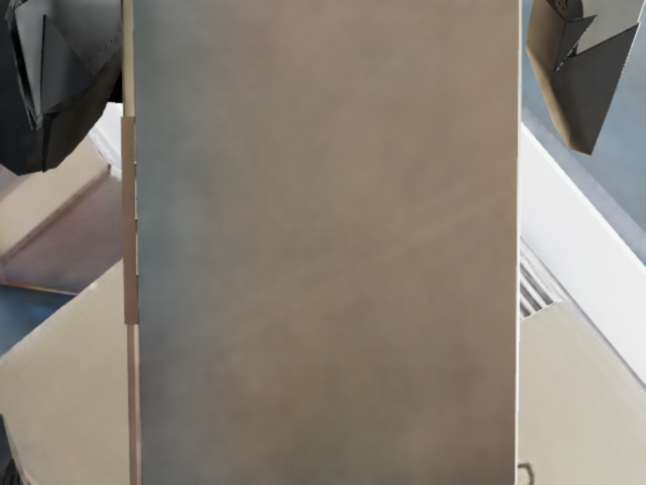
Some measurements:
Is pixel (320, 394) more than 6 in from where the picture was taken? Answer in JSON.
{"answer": false}

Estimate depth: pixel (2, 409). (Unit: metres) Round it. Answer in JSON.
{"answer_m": 0.35}

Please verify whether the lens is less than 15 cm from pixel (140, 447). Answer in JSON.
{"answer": true}

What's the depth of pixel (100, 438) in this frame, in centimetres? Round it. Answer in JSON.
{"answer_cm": 35}

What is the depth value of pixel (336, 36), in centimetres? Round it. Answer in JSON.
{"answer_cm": 9}

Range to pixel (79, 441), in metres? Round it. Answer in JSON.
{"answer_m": 0.35}

